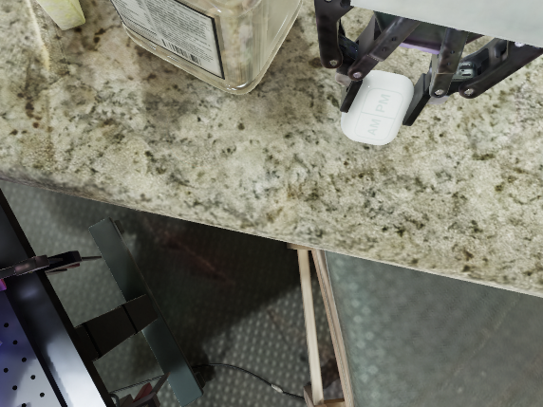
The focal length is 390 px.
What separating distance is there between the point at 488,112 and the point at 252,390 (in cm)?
114.8

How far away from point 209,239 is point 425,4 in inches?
47.65

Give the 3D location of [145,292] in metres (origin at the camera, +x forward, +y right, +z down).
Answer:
(1.166, -0.374, 0.265)

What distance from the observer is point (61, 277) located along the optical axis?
125.2 centimetres

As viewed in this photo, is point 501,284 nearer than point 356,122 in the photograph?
No

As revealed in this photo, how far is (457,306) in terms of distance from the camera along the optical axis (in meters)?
0.643

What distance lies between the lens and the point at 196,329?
1.254 metres

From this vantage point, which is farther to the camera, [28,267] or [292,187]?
[28,267]

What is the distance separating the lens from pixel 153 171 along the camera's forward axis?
0.329 meters

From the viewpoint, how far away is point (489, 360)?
634 millimetres

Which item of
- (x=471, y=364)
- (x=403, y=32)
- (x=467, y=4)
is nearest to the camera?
(x=467, y=4)

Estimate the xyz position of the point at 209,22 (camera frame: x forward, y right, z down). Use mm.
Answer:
(230, -36, -106)

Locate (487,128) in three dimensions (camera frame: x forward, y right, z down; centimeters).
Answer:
(34.6, 19.2, -6.7)

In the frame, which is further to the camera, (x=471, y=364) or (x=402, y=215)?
(x=471, y=364)

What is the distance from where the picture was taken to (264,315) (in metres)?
1.267

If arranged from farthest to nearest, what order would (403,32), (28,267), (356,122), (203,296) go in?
(203,296) → (28,267) → (356,122) → (403,32)

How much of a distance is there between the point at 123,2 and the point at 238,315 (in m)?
1.117

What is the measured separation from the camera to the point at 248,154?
0.334m

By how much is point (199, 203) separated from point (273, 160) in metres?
0.072

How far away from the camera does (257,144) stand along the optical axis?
0.335 meters

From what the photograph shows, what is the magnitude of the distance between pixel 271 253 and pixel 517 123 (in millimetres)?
996

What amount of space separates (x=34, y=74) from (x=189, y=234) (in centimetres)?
97.7

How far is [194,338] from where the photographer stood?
1.250 meters
